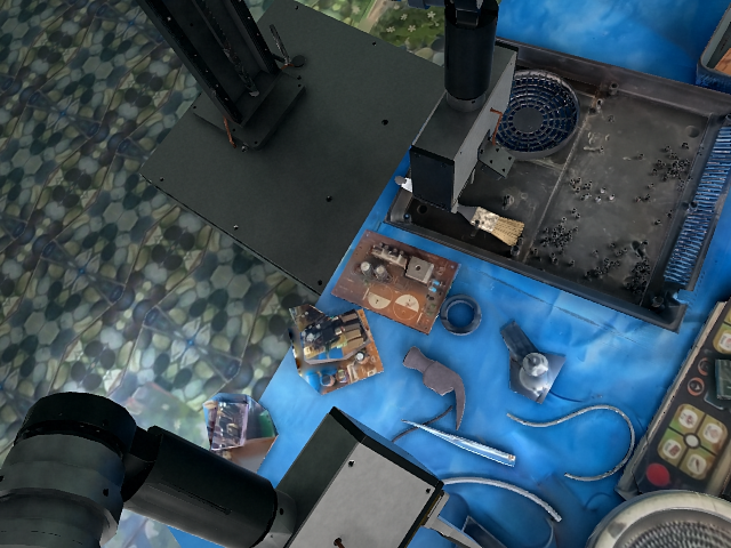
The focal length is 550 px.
The picture puts the light grey cord @ x=554, y=514 at a depth of 59.3 centimeters.
The surface at x=256, y=99 and the light grey cord @ x=554, y=514 are 86.9 centimeters apart.
From the viewpoint of this photo, the surface at x=569, y=417 is 62.3 centimeters away.
The grey metal bracket @ x=528, y=380 and the dark rectangular tray @ x=639, y=140 are 33.8 centimeters apart.
